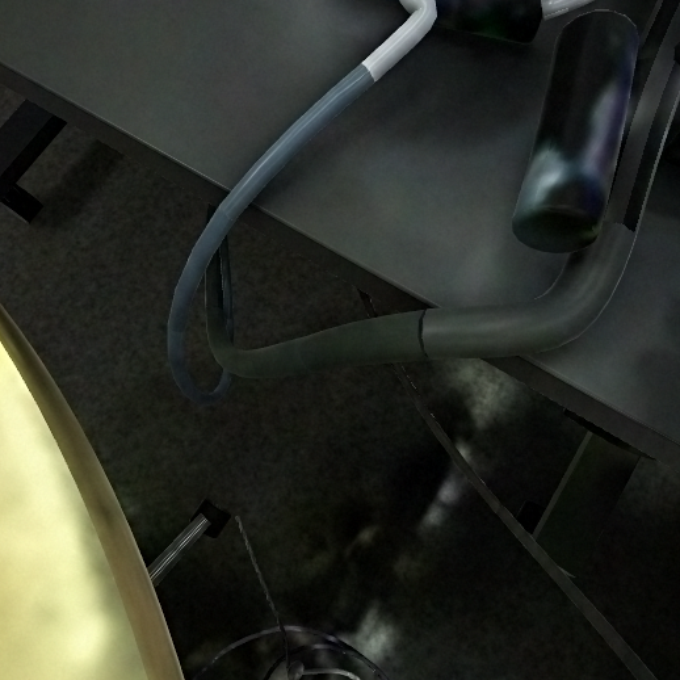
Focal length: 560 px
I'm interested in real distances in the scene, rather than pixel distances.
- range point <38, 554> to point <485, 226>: 6.1 inches
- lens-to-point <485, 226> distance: 6.1 inches
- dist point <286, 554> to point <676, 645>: 21.6 inches
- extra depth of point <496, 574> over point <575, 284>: 26.1 inches
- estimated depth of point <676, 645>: 29.7 inches
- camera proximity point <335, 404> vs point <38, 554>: point <38, 554>
